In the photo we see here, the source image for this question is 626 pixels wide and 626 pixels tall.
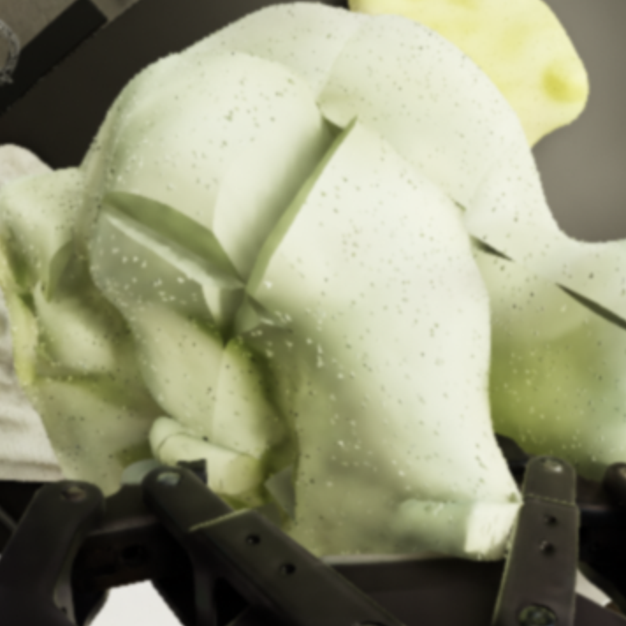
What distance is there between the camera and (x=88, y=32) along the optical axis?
0.941 metres

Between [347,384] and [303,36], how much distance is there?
0.087 meters

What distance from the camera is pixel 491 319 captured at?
143 mm

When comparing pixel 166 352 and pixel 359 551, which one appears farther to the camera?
pixel 166 352

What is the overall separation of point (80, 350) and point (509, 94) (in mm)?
392

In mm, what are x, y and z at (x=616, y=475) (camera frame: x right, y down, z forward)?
(70, 34, 121)

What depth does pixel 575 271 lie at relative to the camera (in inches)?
5.25

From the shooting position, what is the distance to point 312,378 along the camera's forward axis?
126 mm

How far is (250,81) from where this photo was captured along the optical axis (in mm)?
130

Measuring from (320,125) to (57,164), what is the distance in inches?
13.47

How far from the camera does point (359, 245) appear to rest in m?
0.124

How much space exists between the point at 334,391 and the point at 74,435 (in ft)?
0.310

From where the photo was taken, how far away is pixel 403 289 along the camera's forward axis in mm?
122

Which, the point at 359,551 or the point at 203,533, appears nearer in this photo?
the point at 203,533

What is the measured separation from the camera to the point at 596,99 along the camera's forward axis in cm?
49.0

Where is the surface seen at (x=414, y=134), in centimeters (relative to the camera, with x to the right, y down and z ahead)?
(2.6, -4.4, 14.3)

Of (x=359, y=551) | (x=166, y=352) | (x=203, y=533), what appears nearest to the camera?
(x=203, y=533)
